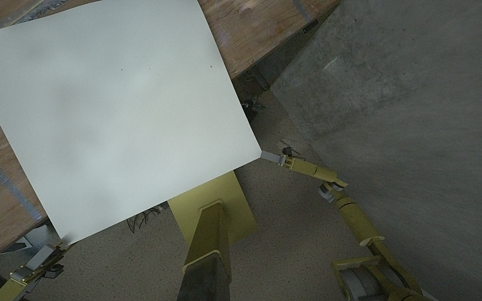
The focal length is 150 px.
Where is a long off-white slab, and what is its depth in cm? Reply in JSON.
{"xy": [69, 81], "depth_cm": 41.5}
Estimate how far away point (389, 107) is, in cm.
68.7
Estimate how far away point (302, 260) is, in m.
1.436
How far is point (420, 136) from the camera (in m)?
0.665
